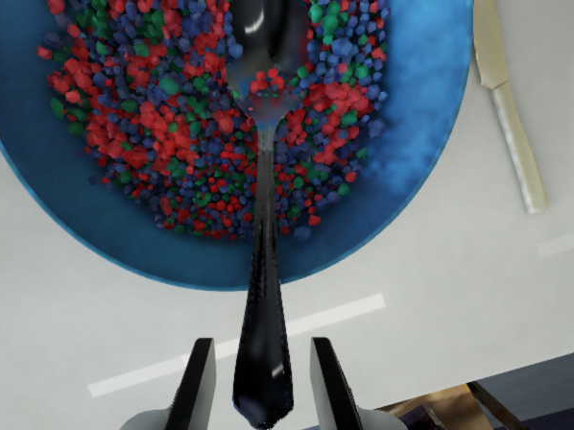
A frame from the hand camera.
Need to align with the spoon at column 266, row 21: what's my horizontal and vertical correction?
right by 0.1cm; up by 13.6cm
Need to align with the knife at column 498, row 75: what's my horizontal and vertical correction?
right by 13.4cm; up by 11.7cm
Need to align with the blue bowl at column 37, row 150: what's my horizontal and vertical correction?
left by 9.2cm; up by 7.6cm
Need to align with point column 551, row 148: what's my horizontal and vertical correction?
right by 17.6cm; up by 7.7cm
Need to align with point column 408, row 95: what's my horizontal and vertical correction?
right by 6.1cm; up by 9.8cm
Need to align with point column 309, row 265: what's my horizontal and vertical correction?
right by 1.8cm; up by 3.0cm
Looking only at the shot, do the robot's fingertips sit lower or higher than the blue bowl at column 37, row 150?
lower
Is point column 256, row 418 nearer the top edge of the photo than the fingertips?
no
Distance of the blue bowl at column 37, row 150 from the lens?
10.4cm
